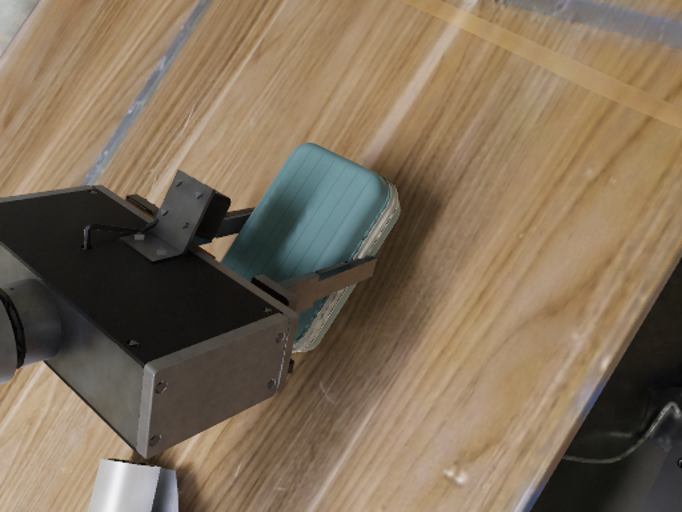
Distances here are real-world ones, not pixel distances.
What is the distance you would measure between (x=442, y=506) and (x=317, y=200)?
0.197m

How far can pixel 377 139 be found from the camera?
519mm

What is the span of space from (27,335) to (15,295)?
17 millimetres

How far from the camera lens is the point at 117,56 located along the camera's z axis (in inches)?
27.27

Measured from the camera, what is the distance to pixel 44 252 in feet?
1.002

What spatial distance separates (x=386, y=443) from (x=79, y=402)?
0.895 ft

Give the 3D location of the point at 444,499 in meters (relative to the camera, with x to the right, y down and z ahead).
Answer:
(0.062, 0.146, 0.408)

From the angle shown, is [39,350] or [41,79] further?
[41,79]

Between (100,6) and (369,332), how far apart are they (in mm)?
504

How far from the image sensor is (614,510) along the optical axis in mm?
1137

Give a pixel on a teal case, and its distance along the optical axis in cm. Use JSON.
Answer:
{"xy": [323, 318], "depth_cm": 40.1}

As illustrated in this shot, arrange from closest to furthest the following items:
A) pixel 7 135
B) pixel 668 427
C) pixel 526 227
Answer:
1. pixel 526 227
2. pixel 7 135
3. pixel 668 427

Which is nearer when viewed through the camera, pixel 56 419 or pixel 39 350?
pixel 39 350

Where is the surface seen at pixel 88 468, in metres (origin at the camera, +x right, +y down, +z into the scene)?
(-0.197, 0.165, 0.531)

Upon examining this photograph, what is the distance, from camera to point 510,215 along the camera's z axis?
0.451 metres

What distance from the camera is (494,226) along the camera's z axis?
454 millimetres

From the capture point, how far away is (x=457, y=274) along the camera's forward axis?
1.488 feet

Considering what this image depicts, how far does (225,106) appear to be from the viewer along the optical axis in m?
0.601
